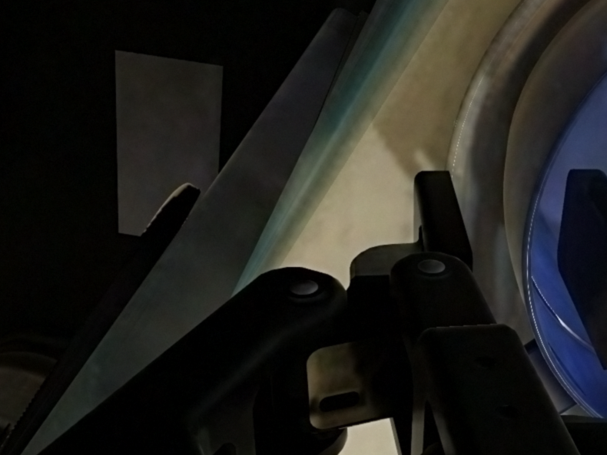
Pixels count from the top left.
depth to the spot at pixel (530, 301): 0.17 m
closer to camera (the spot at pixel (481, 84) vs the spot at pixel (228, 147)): the spot at pixel (481, 84)
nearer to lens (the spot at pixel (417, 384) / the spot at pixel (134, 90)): the spot at pixel (417, 384)
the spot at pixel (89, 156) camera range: 1.35 m
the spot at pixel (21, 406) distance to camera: 1.35 m
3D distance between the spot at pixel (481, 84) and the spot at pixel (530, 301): 0.04 m
